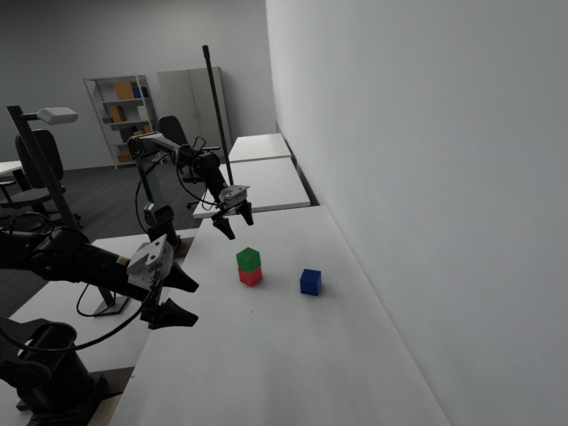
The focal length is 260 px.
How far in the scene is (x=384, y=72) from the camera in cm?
52.4

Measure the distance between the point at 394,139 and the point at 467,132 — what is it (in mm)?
193

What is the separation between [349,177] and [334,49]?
0.423 meters

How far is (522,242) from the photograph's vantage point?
268 millimetres

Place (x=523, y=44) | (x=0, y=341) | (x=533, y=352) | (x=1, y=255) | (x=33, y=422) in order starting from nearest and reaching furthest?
1. (x=523, y=44)
2. (x=533, y=352)
3. (x=1, y=255)
4. (x=0, y=341)
5. (x=33, y=422)

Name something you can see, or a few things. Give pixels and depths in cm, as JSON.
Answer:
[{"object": "blue cube", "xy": [308, 277], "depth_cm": 72.0}, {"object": "green cube", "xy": [249, 260], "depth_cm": 74.1}, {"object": "red cube", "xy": [248, 279], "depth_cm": 76.9}]

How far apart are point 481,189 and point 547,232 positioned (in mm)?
86

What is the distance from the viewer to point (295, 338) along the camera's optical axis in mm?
605

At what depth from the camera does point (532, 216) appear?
10.04 inches

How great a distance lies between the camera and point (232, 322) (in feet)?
2.173

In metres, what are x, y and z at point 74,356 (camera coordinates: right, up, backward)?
(-0.401, -0.276, -0.492)

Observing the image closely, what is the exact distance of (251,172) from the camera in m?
1.888

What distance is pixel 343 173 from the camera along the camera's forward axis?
2.964ft

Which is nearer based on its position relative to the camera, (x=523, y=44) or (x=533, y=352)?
(x=523, y=44)

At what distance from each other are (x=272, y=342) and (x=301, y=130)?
5.021 ft

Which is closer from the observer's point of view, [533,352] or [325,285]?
[533,352]

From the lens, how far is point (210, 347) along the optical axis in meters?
0.602

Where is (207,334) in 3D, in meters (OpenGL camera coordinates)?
(-0.189, -0.301, -0.635)
